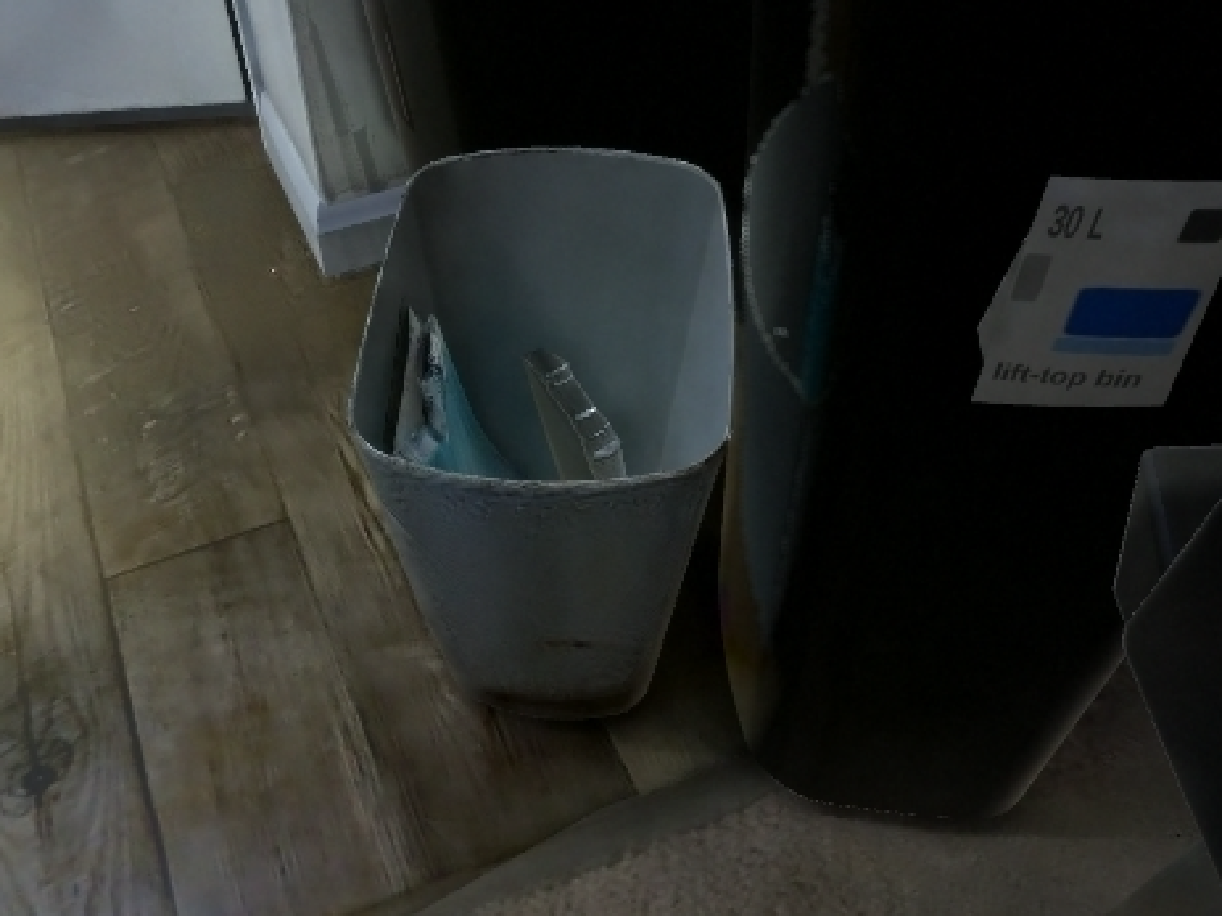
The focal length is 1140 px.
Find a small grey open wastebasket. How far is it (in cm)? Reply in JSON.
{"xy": [460, 252], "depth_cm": 78.4}
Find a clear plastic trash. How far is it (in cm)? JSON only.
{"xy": [579, 444], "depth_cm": 83.9}
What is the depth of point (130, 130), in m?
1.352
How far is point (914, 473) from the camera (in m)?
0.496
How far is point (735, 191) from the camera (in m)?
0.958
